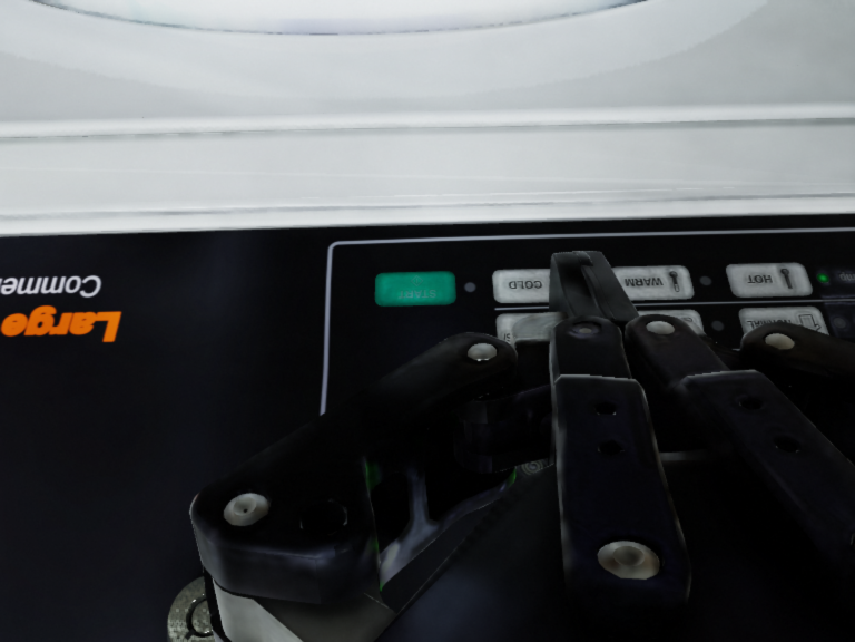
Prompt: How far is the start button @ (439,284) beyond where the jaws currently end, along the gripper axis?
Response: Only counting the approach direction, the start button @ (439,284) is forward of the fingertip plane by 4.0 cm.

Prompt: How far is the spot at (464,270) beyond where the jaws currently end, along the gripper axis?
Response: Only counting the approach direction, the spot at (464,270) is forward of the fingertip plane by 4.5 cm.

Prompt: How far is the hot button @ (786,279) beyond where the jaws currently end, along the gripper axis?
Response: Only counting the approach direction, the hot button @ (786,279) is forward of the fingertip plane by 4.1 cm.

Prompt: How far is the cold button @ (522,280) beyond where the jaws currently end, along the gripper axis?
Response: Only counting the approach direction, the cold button @ (522,280) is forward of the fingertip plane by 4.1 cm.

Prompt: How far is the warm button @ (678,285) beyond where the jaws currently end, along the gripper axis?
Response: Only counting the approach direction, the warm button @ (678,285) is forward of the fingertip plane by 3.9 cm.

Prompt: How far is the spot at (351,347) beyond where the jaws currently end, along the gripper axis?
Response: Only counting the approach direction, the spot at (351,347) is forward of the fingertip plane by 2.3 cm.

Prompt: Before grasping the warm button @ (678,285), should you move the gripper right? Write 1 for yes and 0 for no.
Response: 1

